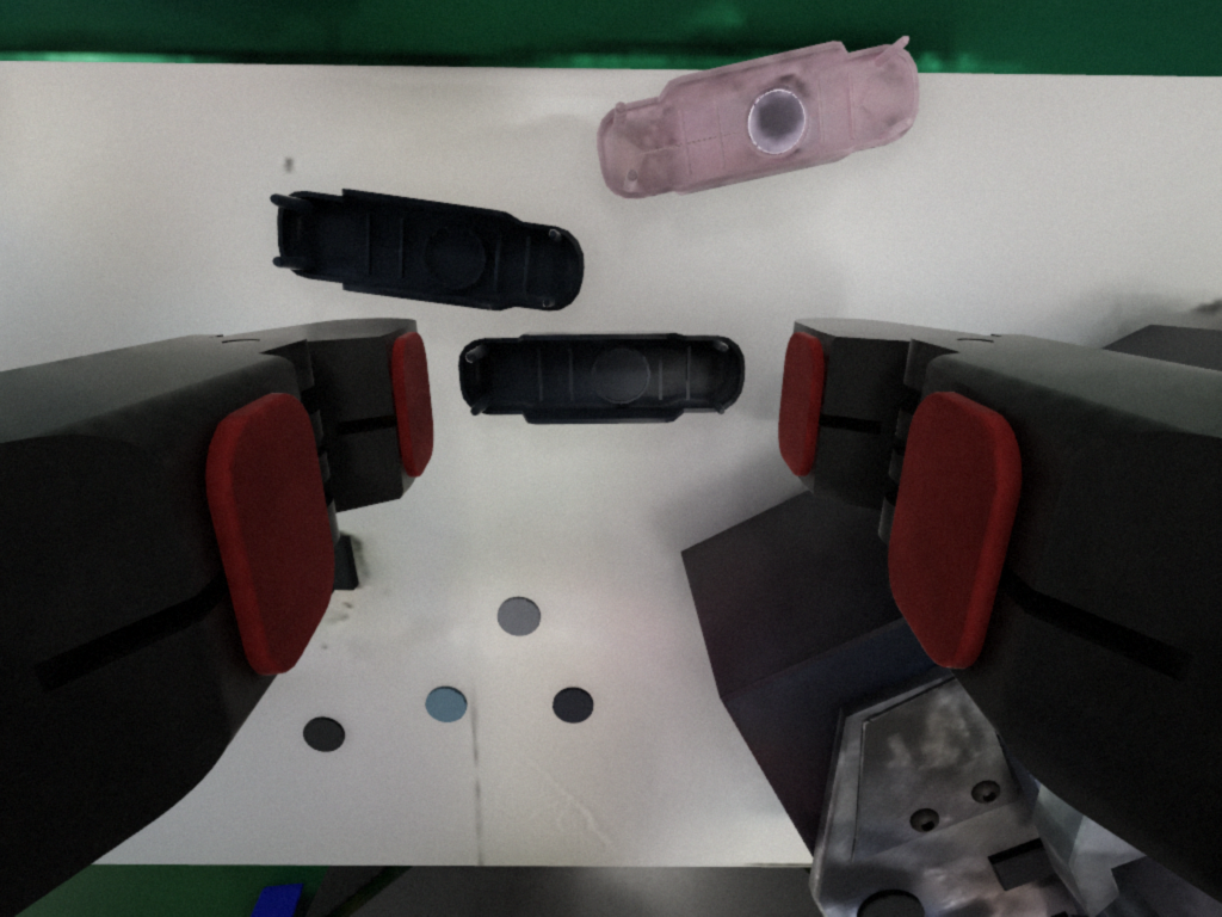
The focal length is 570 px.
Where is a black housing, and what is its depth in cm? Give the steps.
Position in the image: (429, 266)
Opposite edges: (276, 230), (583, 273)
Apparent size = sqrt((583 - 276)^2 + (273 - 230)^2) = 310 px
Physical size: about 9.2 cm
Distance from the camera = focal length * physical size / apparent size = 570 * 9.2 / 310 = 16.9 cm
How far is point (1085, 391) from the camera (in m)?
0.06
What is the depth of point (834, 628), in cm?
13.1
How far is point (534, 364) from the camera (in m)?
0.19
